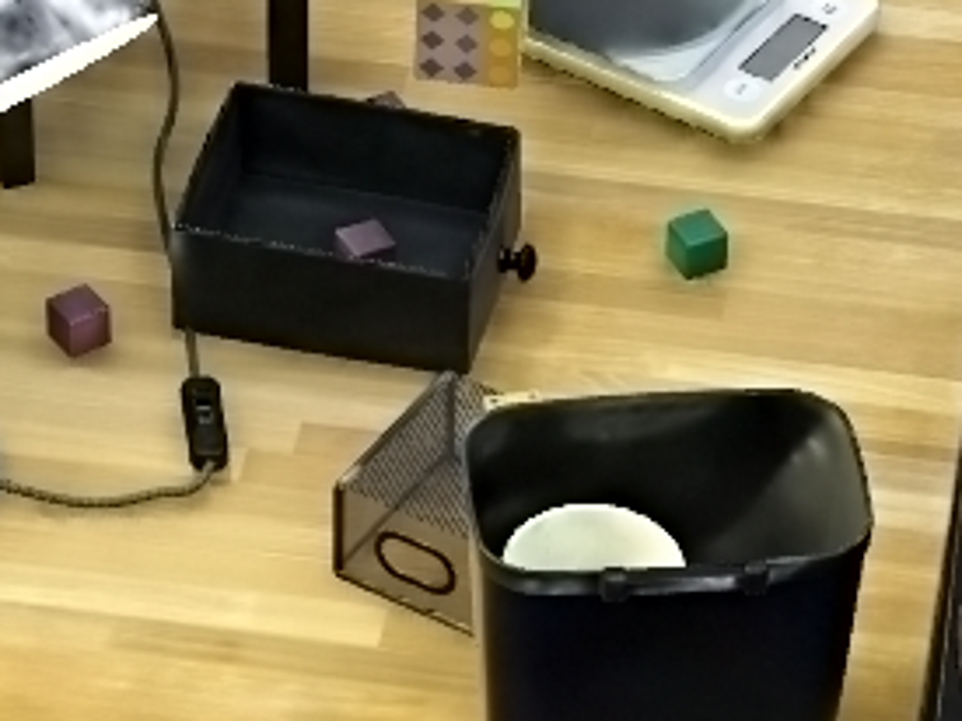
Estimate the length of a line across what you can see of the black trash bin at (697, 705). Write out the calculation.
Physical size ≈ 18.5 cm
Edge pixels: (472, 609), (859, 582)
Size in pixels = √((859 − 472)² + (609 − 582)²) = 388 px
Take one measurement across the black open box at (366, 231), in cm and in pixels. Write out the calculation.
Physical size ≈ 19.3 cm
Edge pixels: (181, 201), (538, 260)
Size in pixels = √((538 − 181)² + (260 − 201)²) = 362 px
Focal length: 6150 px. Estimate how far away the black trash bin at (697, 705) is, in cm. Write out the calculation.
Depth = focal length × physical size / size in pixels = 6150 × 18.5 / 388 = 293.2 cm
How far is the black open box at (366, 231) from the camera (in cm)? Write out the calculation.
Depth = focal length × physical size / size in pixels = 6150 × 19.3 / 362 = 327.9 cm
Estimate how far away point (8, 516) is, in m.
3.16
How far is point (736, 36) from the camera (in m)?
3.47
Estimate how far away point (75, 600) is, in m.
3.11
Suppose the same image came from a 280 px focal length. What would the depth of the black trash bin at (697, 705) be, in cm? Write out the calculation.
Depth = focal length × physical size / size in pixels = 280 × 18.5 / 388 = 13.4 cm
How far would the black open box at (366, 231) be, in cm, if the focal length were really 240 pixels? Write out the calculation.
Depth = focal length × physical size / size in pixels = 240 × 19.3 / 362 = 12.8 cm
